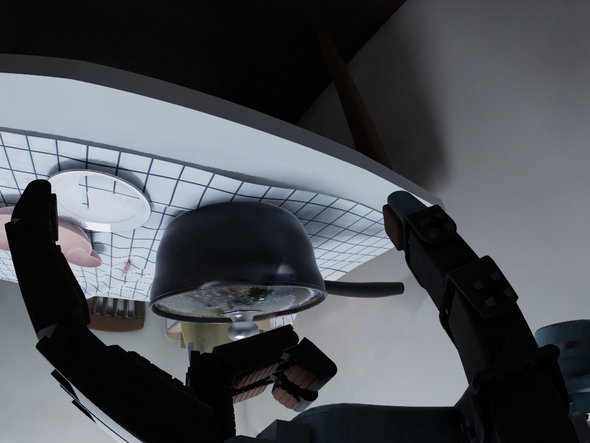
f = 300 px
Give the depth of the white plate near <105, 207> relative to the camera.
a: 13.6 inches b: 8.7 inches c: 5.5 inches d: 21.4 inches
a
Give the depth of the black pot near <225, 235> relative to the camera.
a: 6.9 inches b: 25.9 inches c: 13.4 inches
c
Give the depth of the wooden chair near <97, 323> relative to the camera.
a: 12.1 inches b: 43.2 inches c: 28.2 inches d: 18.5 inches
b
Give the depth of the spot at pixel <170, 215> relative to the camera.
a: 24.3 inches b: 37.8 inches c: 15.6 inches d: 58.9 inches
c
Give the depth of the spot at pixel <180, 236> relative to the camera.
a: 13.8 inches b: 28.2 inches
a
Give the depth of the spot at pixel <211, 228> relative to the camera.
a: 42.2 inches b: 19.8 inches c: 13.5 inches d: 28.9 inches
c
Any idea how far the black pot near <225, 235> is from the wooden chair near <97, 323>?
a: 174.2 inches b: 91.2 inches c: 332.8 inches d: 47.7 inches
d
